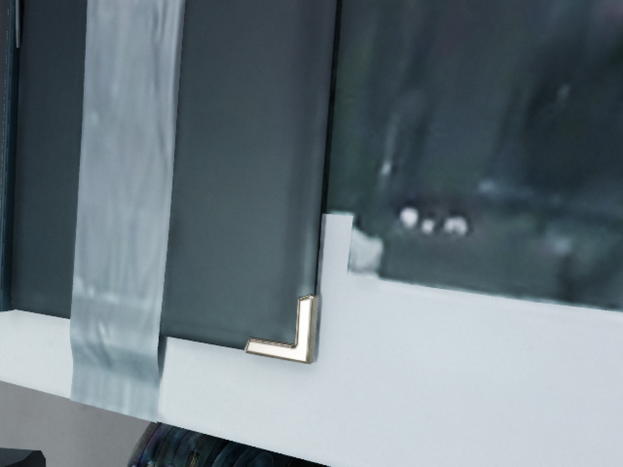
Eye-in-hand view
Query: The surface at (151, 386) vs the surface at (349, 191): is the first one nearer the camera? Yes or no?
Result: no
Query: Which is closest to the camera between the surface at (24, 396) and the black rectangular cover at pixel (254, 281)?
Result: the black rectangular cover at pixel (254, 281)
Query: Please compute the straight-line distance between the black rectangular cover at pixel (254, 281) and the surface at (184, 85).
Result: about 9 centimetres
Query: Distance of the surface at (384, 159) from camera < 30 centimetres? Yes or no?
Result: yes
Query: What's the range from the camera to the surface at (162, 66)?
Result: about 26 centimetres
